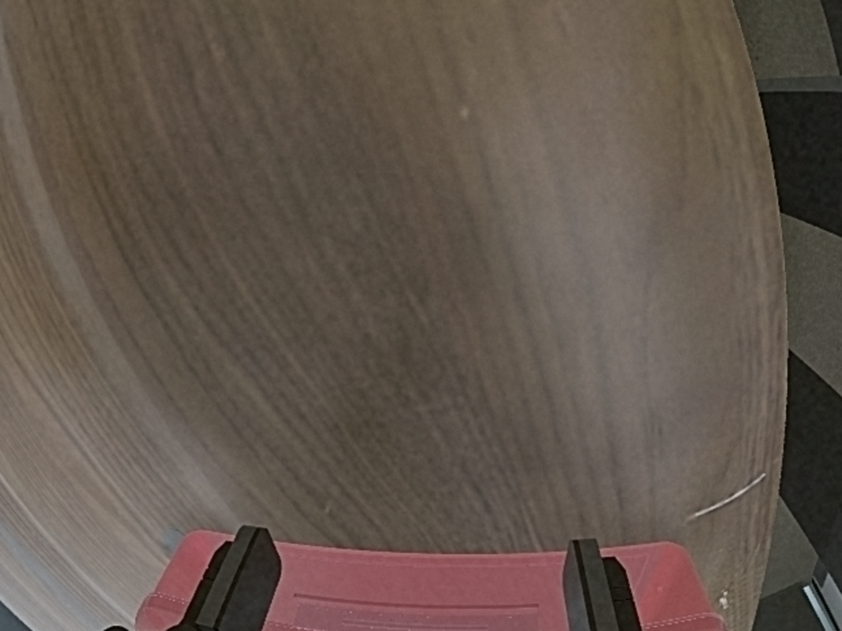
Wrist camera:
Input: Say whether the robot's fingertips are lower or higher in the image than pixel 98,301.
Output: Lower.
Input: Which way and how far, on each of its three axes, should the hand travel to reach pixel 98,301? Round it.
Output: Left 10 centimeters / up 7 centimeters / forward 2 centimeters.
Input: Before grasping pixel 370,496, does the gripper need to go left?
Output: Yes.
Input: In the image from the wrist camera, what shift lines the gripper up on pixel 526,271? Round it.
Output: Right 3 centimeters / up 7 centimeters.
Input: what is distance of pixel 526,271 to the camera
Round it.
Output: 11 centimeters.
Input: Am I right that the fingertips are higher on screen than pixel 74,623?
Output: Yes.
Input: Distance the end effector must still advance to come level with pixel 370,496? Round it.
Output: 2 centimeters.
